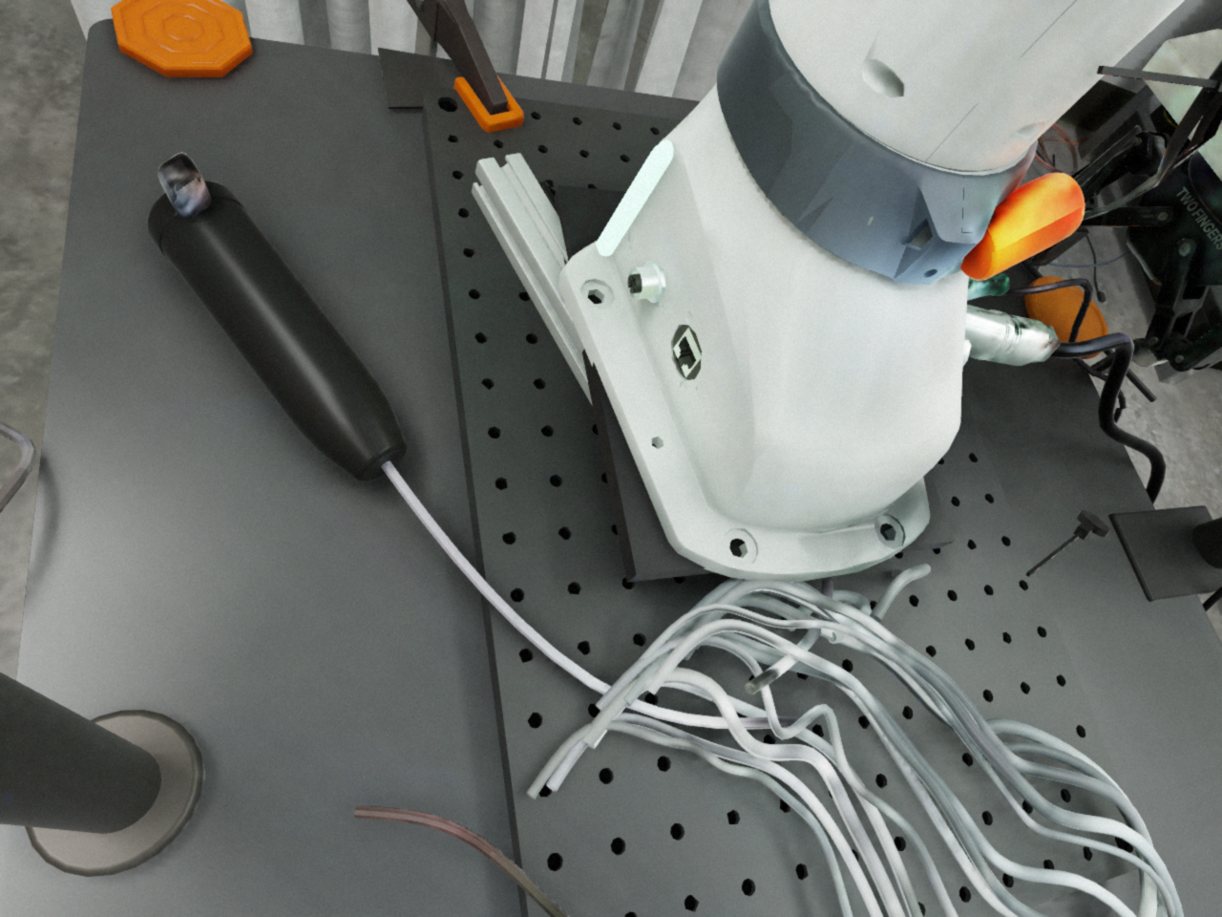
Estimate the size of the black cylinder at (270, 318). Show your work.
Actual size: about 15.0 cm
Edges: (157, 171), (382, 464)
Apparent size = sqrt((382 - 157)^2 + (464 - 171)^2) = 369 px
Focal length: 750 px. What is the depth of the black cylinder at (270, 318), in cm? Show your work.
Distance = focal length * actual size / apparent size = 750 * 15.0 / 369 = 30.5 cm
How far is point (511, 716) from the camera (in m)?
0.297
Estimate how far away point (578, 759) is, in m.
0.298
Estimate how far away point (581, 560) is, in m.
0.333
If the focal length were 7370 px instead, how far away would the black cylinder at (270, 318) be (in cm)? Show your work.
Distance = focal length * actual size / apparent size = 7370 * 15.0 / 369 = 299.6 cm
